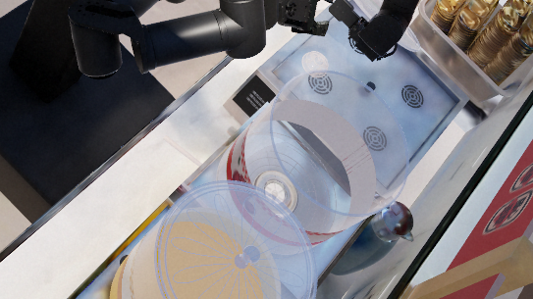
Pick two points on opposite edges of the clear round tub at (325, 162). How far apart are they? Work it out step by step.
Physical size ~ 31.1 cm
Opposite edges: (265, 108), (380, 211)
Size in pixels = sqrt((380 - 265)**2 + (211 - 108)**2) = 154 px
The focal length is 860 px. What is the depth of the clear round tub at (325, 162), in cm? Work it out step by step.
Depth = focal length * physical size / size in pixels = 860 * 31.1 / 154 = 173.7 cm
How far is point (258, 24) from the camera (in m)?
1.490
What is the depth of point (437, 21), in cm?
248.4
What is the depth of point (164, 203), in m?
1.736
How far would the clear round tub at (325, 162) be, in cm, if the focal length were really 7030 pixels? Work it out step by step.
Depth = focal length * physical size / size in pixels = 7030 * 31.1 / 154 = 1419.7 cm
